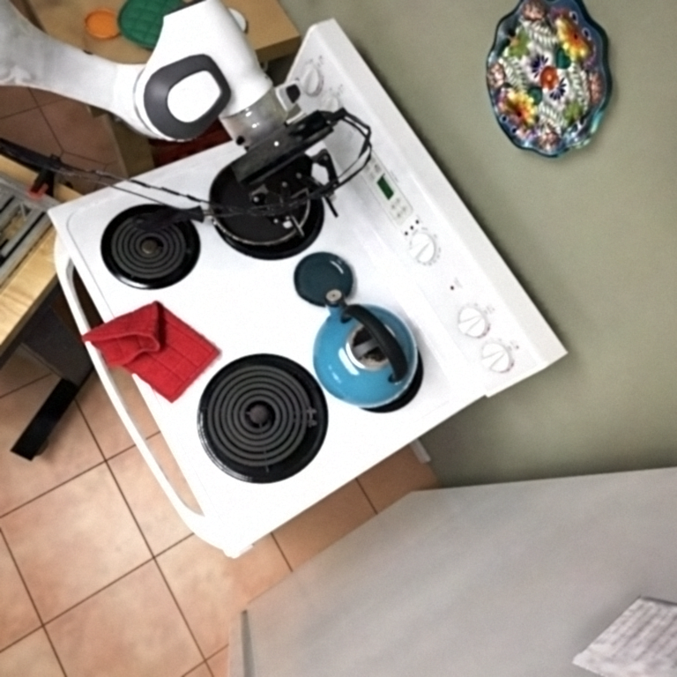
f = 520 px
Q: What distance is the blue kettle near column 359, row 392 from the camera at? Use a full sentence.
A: The depth of the blue kettle near column 359, row 392 is 0.939 metres.
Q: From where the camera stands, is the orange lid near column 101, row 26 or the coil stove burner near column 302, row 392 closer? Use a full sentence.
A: For the orange lid near column 101, row 26 versus the coil stove burner near column 302, row 392, closer to the camera is the coil stove burner.
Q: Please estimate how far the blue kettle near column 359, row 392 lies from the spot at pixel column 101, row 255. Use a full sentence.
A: Between the blue kettle near column 359, row 392 and the spot at pixel column 101, row 255, the distance is 0.576 metres.
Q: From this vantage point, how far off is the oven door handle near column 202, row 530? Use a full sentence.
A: The camera sees the oven door handle near column 202, row 530 at a depth of 0.968 metres.
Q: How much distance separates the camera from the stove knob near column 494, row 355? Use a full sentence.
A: Seen from the camera, the stove knob near column 494, row 355 lies at a depth of 0.892 metres.
